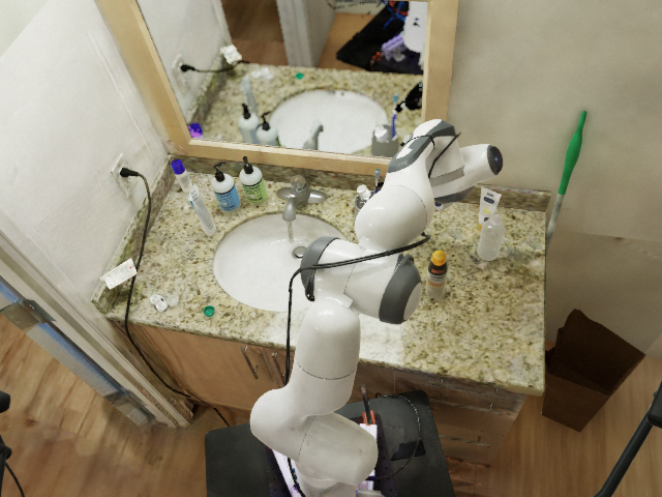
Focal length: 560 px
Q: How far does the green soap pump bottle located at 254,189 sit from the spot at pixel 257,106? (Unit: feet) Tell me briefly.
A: Roughly 0.8 feet.
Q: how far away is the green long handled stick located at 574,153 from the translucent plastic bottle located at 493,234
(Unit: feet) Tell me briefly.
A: 0.9 feet
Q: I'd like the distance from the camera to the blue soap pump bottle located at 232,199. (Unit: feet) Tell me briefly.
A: That's 5.6 feet.
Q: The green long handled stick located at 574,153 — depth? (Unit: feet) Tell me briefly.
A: The green long handled stick located at 574,153 sits about 4.6 feet away.
